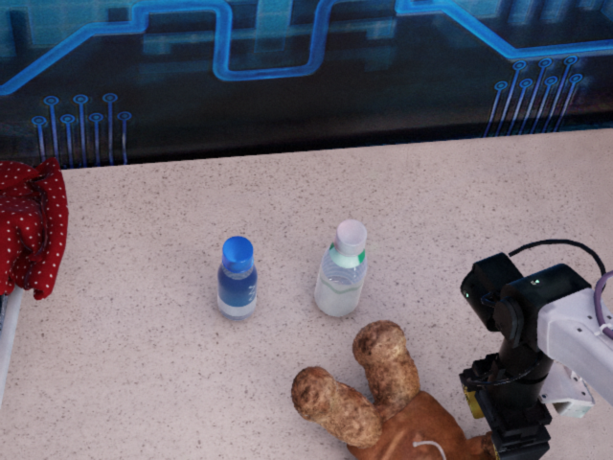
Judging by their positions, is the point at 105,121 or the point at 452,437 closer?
the point at 452,437

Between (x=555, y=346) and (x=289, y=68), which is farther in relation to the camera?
(x=289, y=68)

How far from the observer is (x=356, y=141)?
176.2 centimetres

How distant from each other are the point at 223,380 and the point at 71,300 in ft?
0.71

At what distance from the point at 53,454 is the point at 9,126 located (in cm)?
43.1

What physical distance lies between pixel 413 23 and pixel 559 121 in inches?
13.96

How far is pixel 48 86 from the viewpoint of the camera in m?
1.54

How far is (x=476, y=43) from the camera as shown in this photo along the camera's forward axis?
161.5 centimetres

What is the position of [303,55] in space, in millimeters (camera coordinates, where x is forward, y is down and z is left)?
(1570, -219, 4)

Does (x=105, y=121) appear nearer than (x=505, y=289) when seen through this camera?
No

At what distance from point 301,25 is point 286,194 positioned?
0.25 meters

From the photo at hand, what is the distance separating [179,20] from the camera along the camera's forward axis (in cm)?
147.5

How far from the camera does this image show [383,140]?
1772 millimetres

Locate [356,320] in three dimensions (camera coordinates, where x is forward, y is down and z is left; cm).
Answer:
(158.1, 11.4, -6.4)

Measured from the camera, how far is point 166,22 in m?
1.48

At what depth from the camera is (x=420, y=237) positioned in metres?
1.66

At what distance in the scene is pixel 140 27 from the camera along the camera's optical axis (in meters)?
1.48
